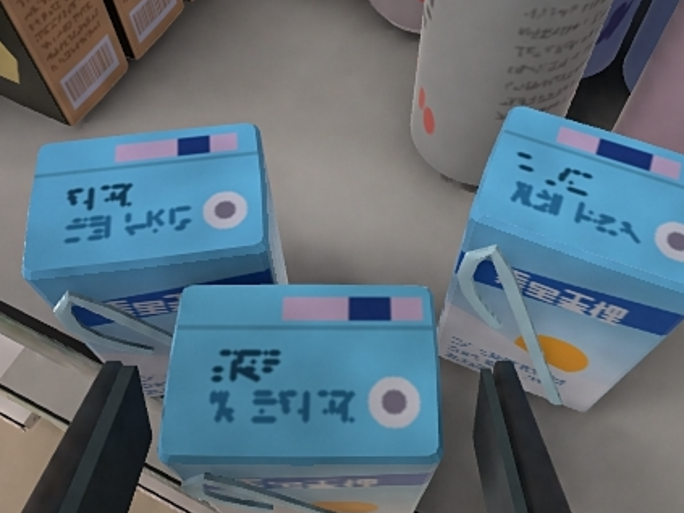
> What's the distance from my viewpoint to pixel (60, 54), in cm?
24.0 cm
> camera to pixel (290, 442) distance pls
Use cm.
12.0 cm
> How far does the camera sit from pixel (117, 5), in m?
0.255 m
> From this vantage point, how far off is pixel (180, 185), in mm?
146 mm
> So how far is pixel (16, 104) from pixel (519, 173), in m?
0.217 m
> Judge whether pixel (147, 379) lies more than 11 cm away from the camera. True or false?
True
